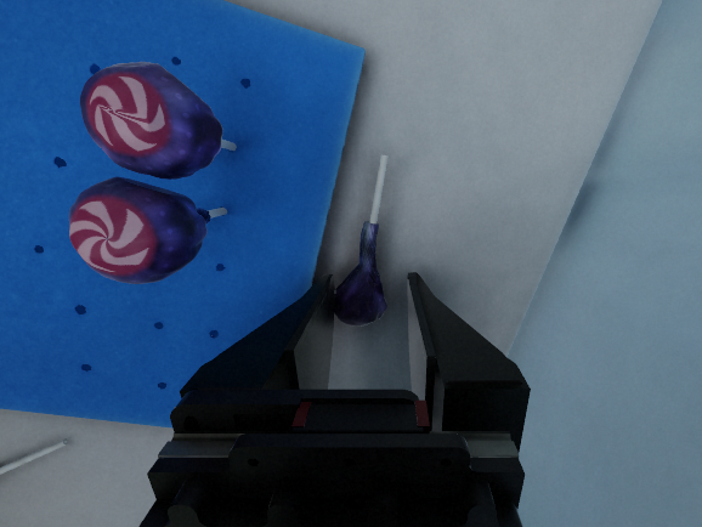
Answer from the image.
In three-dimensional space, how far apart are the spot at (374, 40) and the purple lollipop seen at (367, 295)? approximately 11.5 centimeters
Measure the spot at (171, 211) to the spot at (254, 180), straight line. approximately 6.3 centimeters
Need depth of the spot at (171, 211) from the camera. approximately 8.5 centimeters
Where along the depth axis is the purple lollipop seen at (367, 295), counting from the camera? approximately 14.6 centimeters
